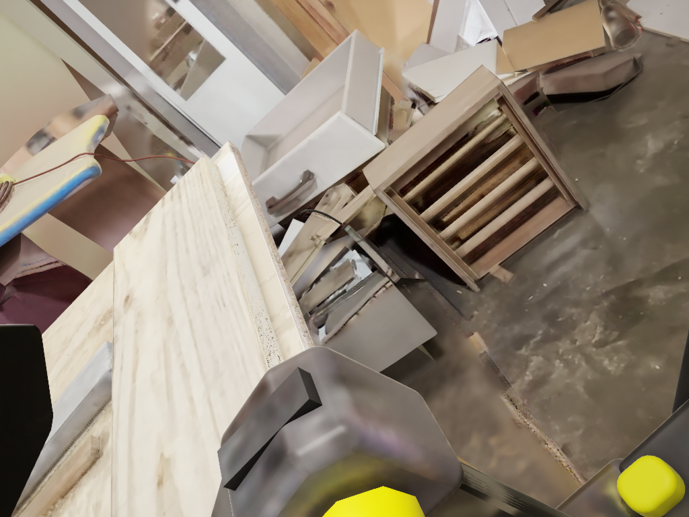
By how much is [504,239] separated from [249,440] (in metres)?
1.570

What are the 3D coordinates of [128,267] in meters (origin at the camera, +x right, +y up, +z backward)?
(-0.212, -0.009, -0.597)

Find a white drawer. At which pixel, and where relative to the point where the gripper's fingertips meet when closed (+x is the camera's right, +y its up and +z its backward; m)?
(344, 130), offset (-0.005, 0.312, -1.330)

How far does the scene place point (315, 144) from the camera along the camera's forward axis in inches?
57.31

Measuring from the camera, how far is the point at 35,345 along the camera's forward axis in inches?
2.95

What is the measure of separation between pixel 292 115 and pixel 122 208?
1.956ft

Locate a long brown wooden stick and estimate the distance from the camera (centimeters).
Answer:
(47, 496), 47.8 centimeters

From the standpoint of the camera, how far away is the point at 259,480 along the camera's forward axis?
0.083 m

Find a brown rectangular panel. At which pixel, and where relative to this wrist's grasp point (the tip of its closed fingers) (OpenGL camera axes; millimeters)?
[539, 46], offset (567, 636, -1706)

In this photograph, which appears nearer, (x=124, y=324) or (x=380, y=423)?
(x=380, y=423)

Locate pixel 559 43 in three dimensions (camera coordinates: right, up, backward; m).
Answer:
(0.616, 0.616, -1.743)

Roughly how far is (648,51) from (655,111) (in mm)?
234

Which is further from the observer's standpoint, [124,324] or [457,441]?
[457,441]

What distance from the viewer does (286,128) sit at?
6.150ft

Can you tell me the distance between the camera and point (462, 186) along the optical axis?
55.61 inches

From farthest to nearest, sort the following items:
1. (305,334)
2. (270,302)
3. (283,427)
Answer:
(270,302)
(305,334)
(283,427)

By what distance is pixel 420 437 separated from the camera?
0.090 meters

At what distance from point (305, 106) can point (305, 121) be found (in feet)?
0.159

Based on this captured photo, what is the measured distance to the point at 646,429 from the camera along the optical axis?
112.5 cm

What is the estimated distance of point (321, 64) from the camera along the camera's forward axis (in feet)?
5.490
